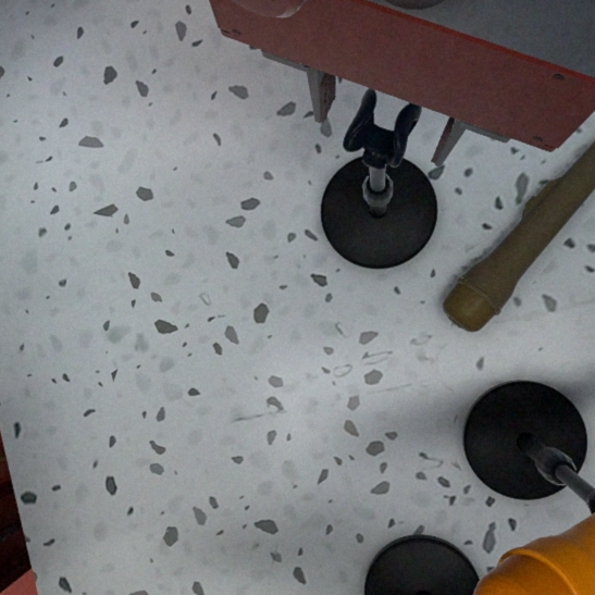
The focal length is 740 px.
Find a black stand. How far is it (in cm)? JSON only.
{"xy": [358, 207], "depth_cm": 71.7}
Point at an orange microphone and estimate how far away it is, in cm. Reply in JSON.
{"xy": [529, 590], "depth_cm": 35.1}
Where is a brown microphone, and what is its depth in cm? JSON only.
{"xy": [519, 248], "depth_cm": 67.6}
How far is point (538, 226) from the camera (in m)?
0.68
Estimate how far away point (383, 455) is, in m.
0.73
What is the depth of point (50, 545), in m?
0.79
